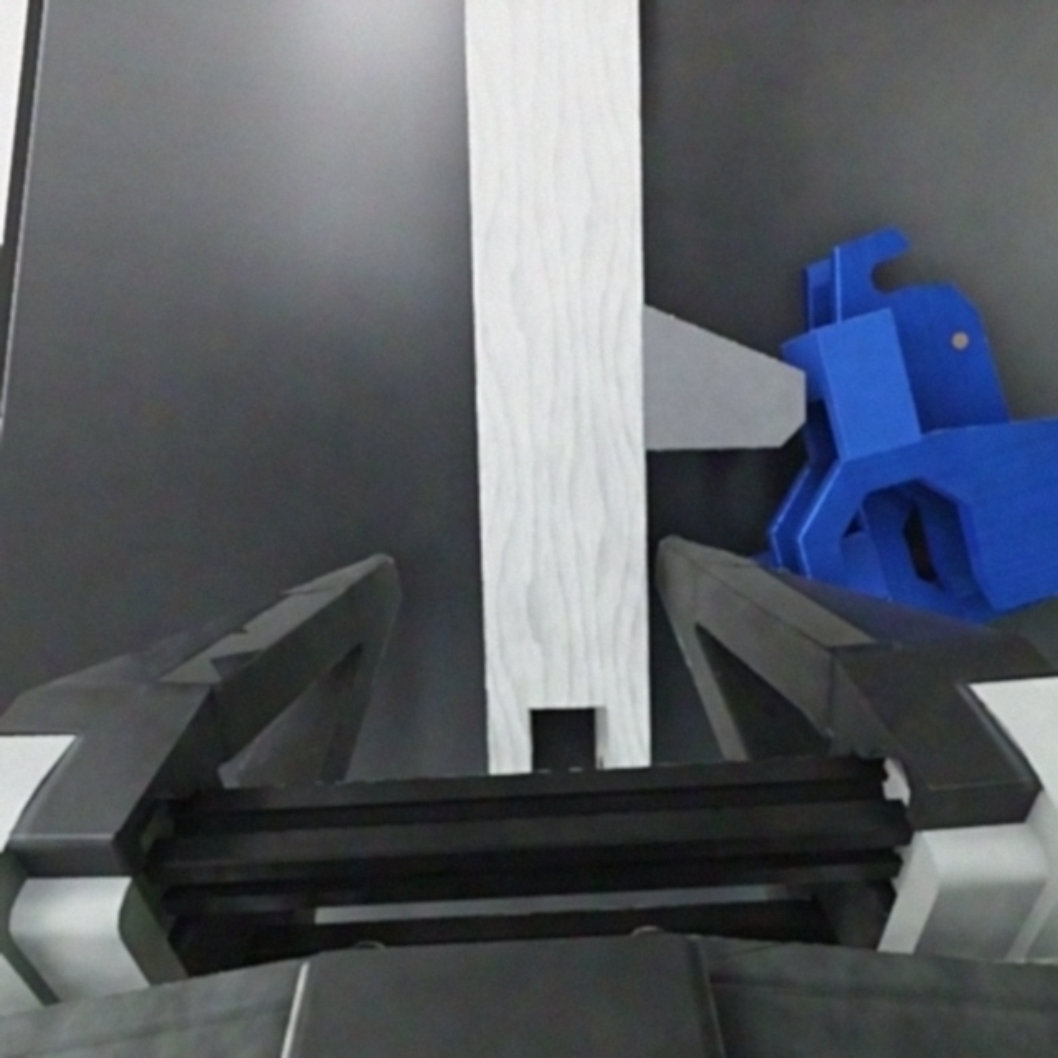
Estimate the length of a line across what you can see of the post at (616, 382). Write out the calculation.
Physical size ≈ 6.7 cm
Edge pixels: (477, 387), (805, 377)
Size in pixels = √((805 - 477)² + (387 - 377)²) = 328 px
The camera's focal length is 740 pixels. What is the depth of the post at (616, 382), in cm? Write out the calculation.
Distance from the camera = focal length × physical size / size in pixels = 740 × 6.7 / 328 = 15.1 cm
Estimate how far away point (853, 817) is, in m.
0.08
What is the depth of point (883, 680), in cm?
8.4
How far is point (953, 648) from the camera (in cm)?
8.8
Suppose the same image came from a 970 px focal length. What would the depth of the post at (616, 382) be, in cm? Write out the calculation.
Distance from the camera = focal length × physical size / size in pixels = 970 × 6.7 / 328 = 19.8 cm
